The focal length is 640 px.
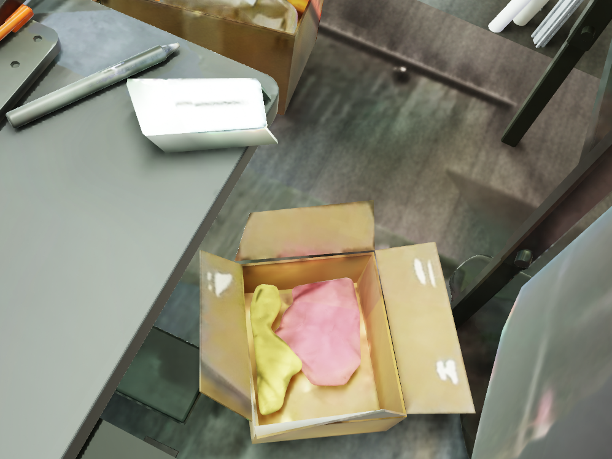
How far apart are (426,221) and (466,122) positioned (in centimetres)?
26.7

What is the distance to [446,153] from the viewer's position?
4.352 feet

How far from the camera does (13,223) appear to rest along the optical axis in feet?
1.261

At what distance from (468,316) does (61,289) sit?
827 mm

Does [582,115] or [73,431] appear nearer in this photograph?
[73,431]

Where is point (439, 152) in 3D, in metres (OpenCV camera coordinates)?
(0.277, -0.159, 1.325)

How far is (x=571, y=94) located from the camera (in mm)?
1437

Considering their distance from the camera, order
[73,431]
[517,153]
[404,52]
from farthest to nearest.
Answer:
[404,52] → [517,153] → [73,431]

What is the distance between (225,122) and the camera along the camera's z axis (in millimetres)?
402

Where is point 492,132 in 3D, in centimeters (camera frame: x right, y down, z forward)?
(39.7, -20.7, 136.5)

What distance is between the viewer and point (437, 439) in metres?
1.065

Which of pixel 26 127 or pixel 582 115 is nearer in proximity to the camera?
pixel 26 127

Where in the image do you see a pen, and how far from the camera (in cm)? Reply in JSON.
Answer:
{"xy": [48, 100], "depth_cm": 41.3}

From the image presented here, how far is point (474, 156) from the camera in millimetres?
1331

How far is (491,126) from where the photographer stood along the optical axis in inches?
54.00

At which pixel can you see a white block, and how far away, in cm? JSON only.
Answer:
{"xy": [214, 118], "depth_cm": 40.2}

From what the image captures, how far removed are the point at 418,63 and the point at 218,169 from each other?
110.5cm

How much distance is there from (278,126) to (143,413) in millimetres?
614

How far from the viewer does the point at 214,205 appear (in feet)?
1.341
